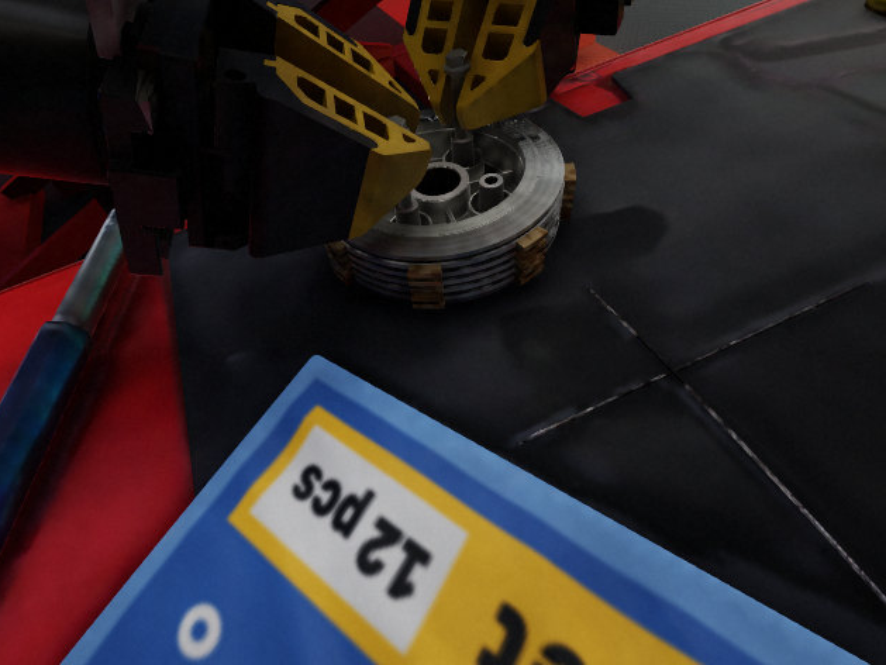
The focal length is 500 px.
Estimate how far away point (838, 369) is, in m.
0.169
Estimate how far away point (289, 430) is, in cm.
18.4
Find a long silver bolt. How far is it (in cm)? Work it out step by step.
Pixel: (457, 75)
Edges: (457, 49), (457, 139)
Size in the image = 139 - 49 = 90 px
Real size ≈ 3.8 cm
Depth = focal length × real size / size in the image = 500 × 3.8 / 90 = 21.1 cm
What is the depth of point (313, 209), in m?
0.163
